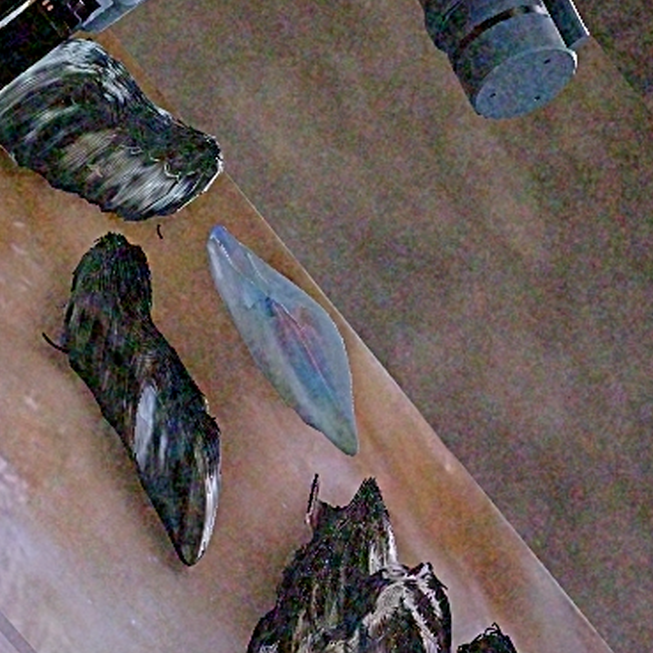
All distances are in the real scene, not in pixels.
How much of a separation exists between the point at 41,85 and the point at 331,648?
37.7 centimetres

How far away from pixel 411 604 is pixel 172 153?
32.4 centimetres

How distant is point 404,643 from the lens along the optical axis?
1015mm

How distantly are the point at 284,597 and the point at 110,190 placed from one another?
280mm

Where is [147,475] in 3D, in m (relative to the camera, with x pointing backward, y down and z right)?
(-0.975, 0.086, -0.103)

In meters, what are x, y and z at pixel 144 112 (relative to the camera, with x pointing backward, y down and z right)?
(-1.072, -0.136, -0.116)

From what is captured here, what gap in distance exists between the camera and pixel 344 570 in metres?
1.022

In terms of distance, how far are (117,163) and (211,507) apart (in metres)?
0.235

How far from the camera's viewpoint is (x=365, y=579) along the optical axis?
1.034 m

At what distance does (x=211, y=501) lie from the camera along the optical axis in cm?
97.7

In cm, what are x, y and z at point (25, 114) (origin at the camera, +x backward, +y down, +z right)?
(-101.5, -12.7, -18.1)

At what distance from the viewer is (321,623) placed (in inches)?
39.07

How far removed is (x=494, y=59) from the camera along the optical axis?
3.509 ft

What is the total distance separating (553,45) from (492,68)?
0.134ft

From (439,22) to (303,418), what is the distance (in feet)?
0.899

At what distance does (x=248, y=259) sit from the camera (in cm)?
111.9

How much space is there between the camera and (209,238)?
1115 millimetres

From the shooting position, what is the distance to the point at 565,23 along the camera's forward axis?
3.544 feet
